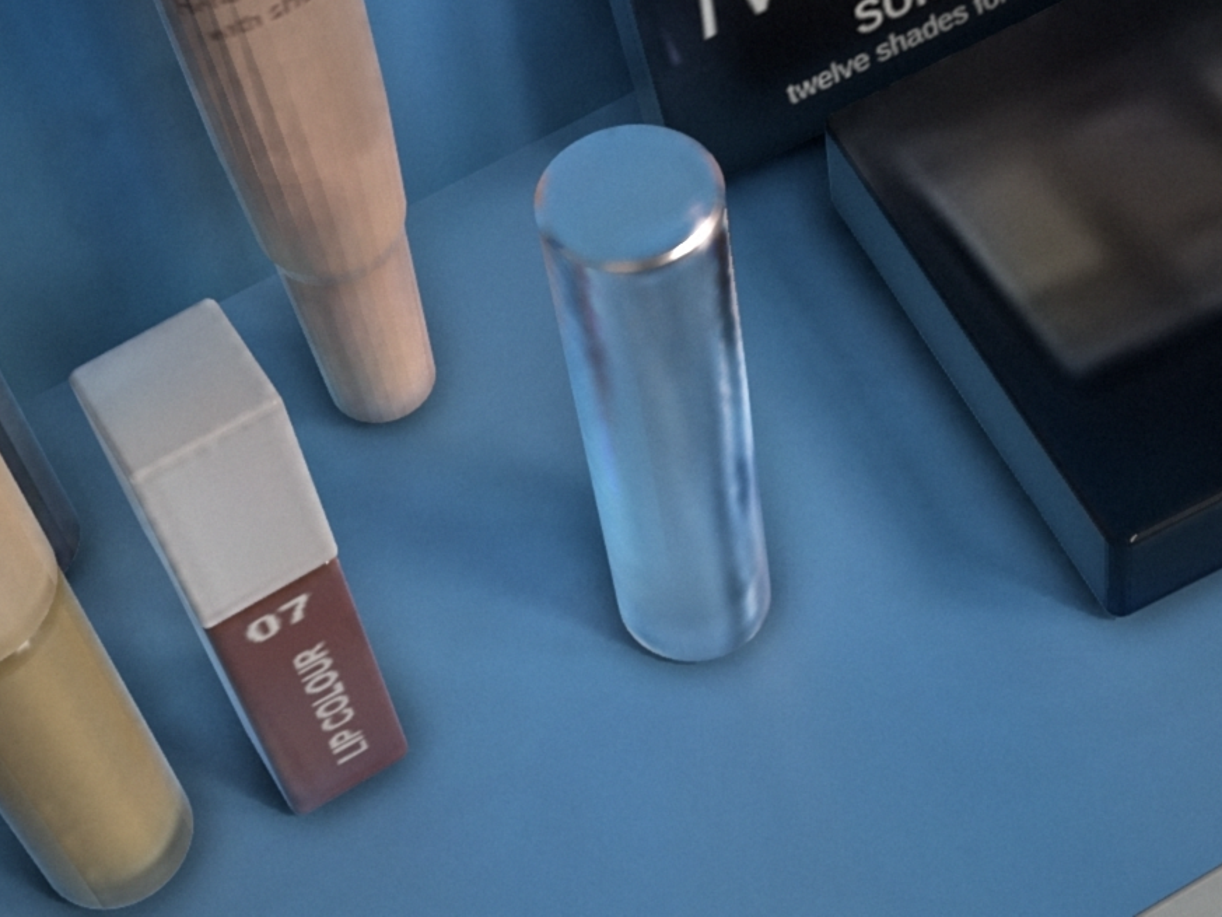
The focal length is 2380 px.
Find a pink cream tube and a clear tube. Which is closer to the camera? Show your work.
Pink cream tube: pixel (283, 20), depth: about 23.8 cm
Clear tube: pixel (665, 245), depth: about 21.3 cm
Compare the depths: 21.3 < 23.8
Closer: clear tube
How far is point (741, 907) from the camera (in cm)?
25.3
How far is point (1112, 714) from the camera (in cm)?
25.9
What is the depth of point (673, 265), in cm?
21.3
